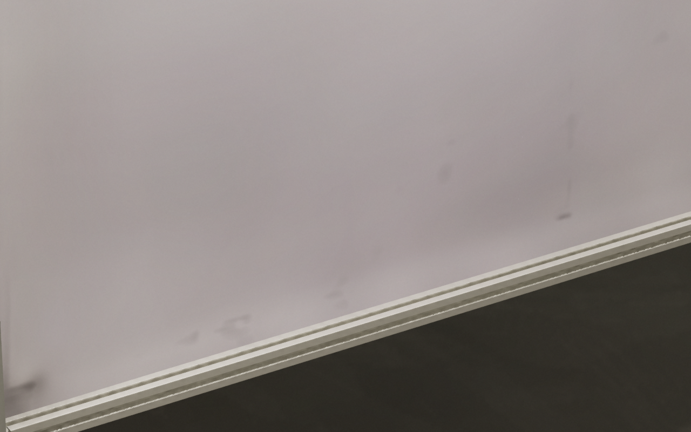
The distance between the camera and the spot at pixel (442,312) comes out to 3.0 metres.
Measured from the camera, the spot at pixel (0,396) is 2.7 metres away.
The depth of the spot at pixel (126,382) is 2.8 metres.
